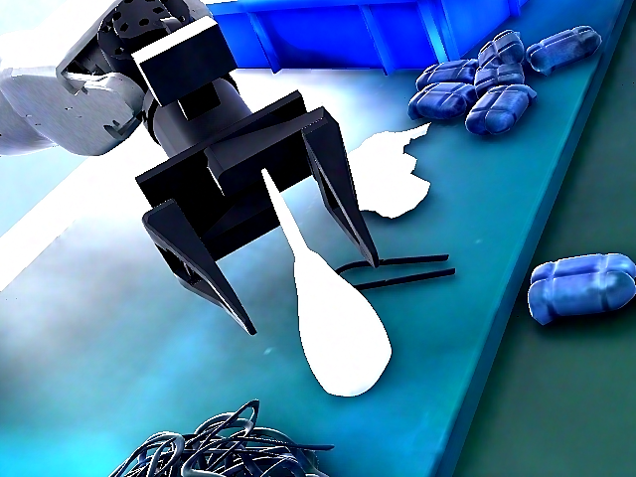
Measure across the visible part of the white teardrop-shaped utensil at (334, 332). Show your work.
Real span: about 3.9 cm
Opposite edges: (304, 351), (373, 309)
Span in pixels = sqrt((373 - 304)^2 + (351 - 309)^2) = 81 px
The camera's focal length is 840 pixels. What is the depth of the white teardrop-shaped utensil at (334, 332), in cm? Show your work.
Distance from the camera = focal length * real span / span in pixels = 840 * 3.9 / 81 = 40.4 cm
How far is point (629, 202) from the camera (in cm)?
46.1
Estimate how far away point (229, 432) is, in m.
0.413
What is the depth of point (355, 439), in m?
0.375
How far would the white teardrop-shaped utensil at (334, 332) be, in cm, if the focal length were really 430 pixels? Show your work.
Distance from the camera = focal length * real span / span in pixels = 430 * 3.9 / 81 = 20.7 cm
